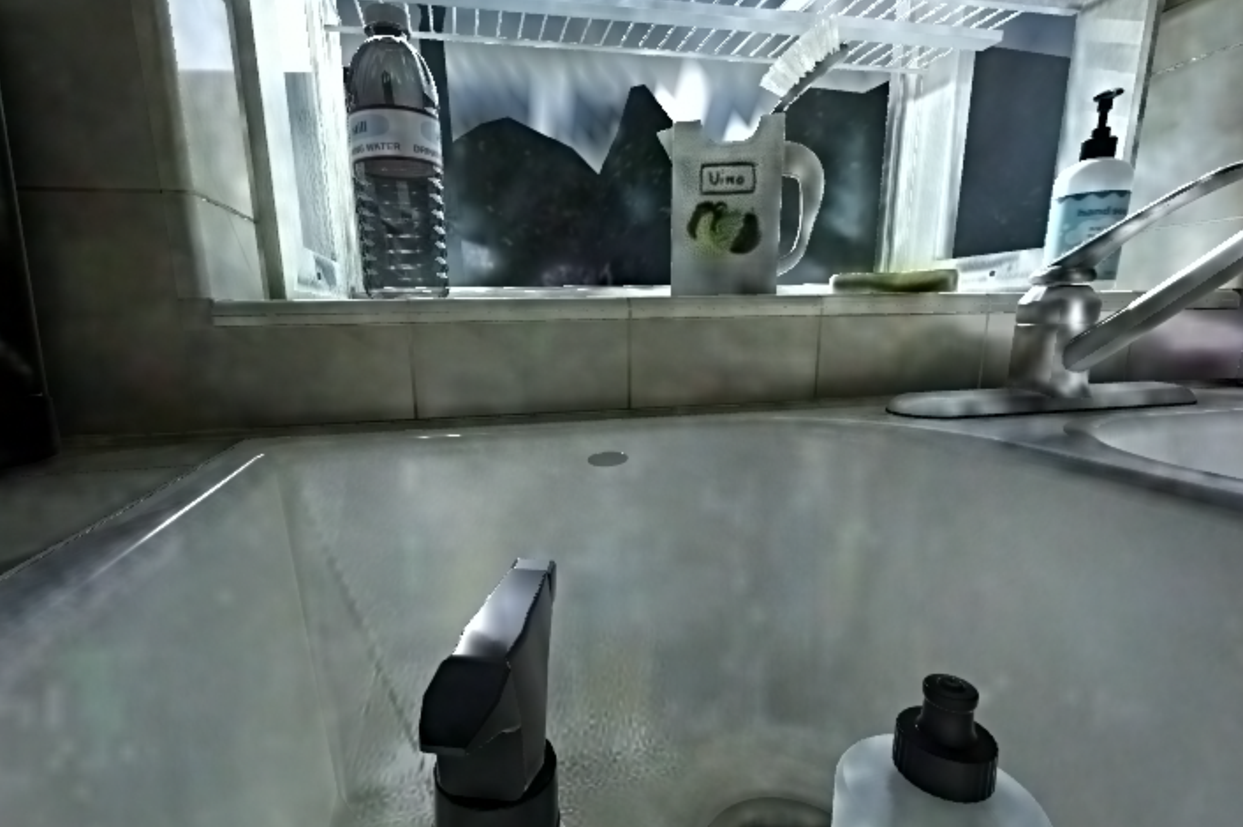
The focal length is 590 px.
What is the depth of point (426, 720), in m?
0.115
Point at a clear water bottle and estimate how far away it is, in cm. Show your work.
Position in the image: (411, 189)
Edges: (352, 164), (441, 157)
Span in the image = √((441 − 352)² + (164 − 157)²) = 89 px
Actual span ≈ 6.1 cm
Distance = focal length × actual span / span in the image = 590 × 6.1 / 89 = 40.4 cm
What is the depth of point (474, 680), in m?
0.125
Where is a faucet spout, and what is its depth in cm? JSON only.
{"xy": [1111, 335], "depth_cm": 38.9}
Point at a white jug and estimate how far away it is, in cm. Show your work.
Position in the image: (710, 185)
Edges: (672, 212), (822, 200)
Span in the image = √((822 − 672)² + (212 − 200)²) = 150 px
Actual span ≈ 15.7 cm
Distance = focal length × actual span / span in the image = 590 × 15.7 / 150 = 61.8 cm
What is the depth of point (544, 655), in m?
0.164
